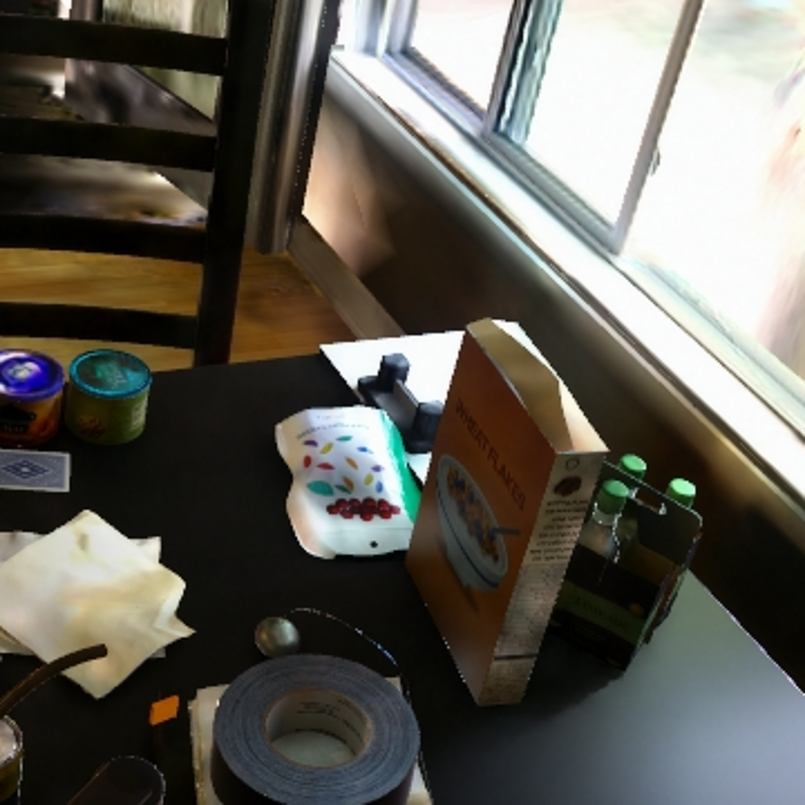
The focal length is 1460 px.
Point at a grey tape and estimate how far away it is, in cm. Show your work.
Location: (238, 772)
Edges: (212, 730), (417, 730)
Span in pixels = 417 - 212 = 205 px
Actual span ≈ 15.4 cm
Depth = focal length · actual span / span in pixels = 1460 · 15.4 / 205 = 109.7 cm
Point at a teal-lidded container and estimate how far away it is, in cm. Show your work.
Location: (95, 381)
Edges: (69, 373), (149, 373)
Span in pixels = 149 - 69 = 80 px
Actual span ≈ 8.3 cm
Depth = focal length · actual span / span in pixels = 1460 · 8.3 / 80 = 151.5 cm
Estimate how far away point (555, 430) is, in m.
1.180
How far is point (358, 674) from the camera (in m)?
1.148
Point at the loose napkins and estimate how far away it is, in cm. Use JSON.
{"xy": [81, 582], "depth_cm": 132.6}
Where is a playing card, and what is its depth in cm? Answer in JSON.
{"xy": [50, 470], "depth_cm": 147.5}
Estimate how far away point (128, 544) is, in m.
1.391
